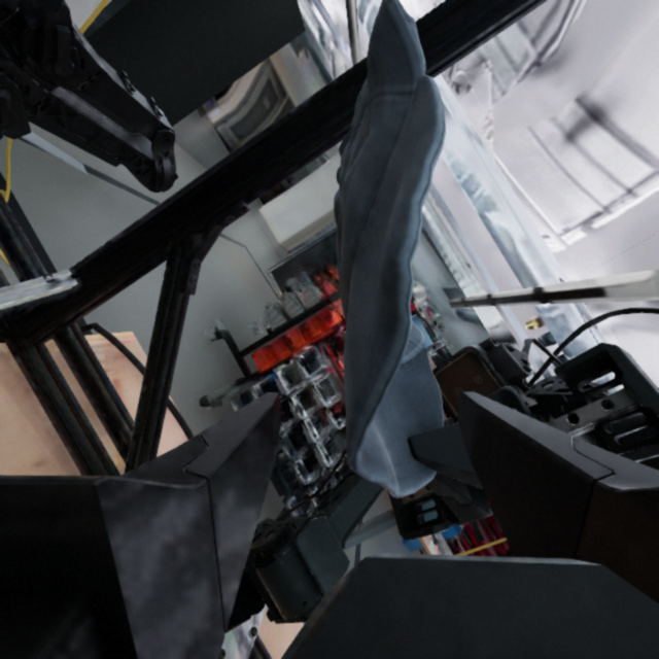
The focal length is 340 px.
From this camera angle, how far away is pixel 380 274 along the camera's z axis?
0.09 meters

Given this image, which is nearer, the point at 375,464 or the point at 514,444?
the point at 514,444

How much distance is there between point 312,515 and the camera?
384 mm

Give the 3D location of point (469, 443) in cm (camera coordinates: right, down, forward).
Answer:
(4.0, 3.3, 10.0)

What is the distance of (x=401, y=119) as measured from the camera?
132mm

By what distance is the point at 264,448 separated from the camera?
0.09 metres

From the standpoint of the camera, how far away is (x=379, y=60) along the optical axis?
0.476 ft

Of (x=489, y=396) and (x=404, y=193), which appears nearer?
(x=404, y=193)

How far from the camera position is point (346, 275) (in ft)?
0.53

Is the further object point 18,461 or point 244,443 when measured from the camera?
point 18,461

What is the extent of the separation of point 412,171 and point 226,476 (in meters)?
0.09

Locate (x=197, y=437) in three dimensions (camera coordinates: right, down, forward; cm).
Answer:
(-2.8, 2.3, 7.4)

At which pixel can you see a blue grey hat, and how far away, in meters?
(393,114), 0.136 meters

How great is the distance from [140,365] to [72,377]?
4.24 inches

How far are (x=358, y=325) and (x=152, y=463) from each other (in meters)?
0.07

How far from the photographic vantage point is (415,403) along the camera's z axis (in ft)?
0.65

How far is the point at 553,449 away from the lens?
0.07 metres

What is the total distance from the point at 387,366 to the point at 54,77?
20.07 inches
